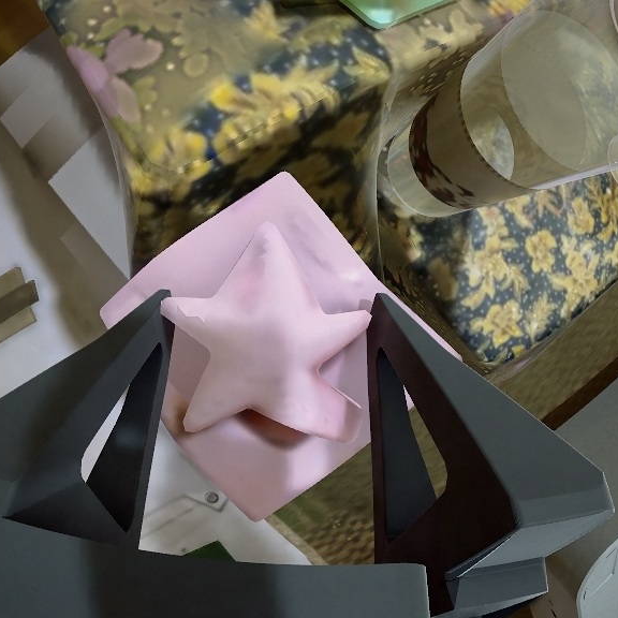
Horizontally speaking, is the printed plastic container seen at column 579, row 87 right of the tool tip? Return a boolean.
true
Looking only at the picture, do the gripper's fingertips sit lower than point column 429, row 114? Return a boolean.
true
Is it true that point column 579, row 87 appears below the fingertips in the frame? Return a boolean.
false
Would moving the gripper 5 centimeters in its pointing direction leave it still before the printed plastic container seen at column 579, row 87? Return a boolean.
false
